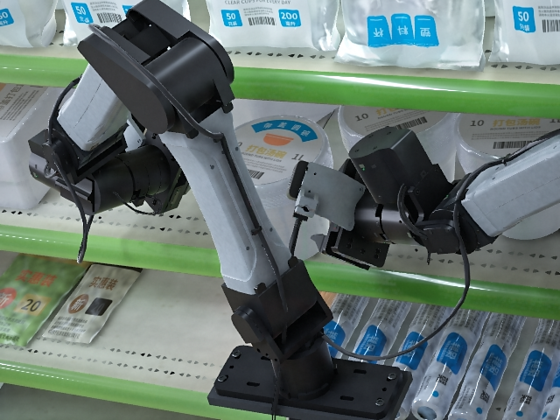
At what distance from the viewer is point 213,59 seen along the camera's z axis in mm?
1467

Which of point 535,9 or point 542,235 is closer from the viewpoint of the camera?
point 535,9

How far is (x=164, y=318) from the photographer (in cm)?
221.5

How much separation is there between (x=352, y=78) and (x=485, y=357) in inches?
20.52

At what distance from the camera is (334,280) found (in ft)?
5.908

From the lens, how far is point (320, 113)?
203.6 centimetres

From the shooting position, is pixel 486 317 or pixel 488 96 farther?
pixel 486 317

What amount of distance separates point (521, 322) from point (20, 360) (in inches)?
28.35

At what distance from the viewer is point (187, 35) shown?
4.883 feet

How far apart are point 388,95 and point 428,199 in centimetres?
11.5

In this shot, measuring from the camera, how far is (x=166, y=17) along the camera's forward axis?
1.492 m

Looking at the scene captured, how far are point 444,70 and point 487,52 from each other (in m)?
0.050

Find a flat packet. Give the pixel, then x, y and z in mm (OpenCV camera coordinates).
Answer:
(106,285), at (-259, 113, 2288)

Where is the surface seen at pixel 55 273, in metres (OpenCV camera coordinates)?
(-0.342, 0.097, 2.338)

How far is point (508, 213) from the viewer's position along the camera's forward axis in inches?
58.23

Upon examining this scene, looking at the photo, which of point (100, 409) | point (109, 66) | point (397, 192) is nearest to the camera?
point (109, 66)

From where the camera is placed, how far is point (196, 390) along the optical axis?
6.833 feet

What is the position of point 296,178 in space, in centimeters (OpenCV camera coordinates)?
(1.7, -3.3, 164.4)

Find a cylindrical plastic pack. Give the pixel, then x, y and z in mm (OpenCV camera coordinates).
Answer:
(494, 362), at (273, 194, 1951)
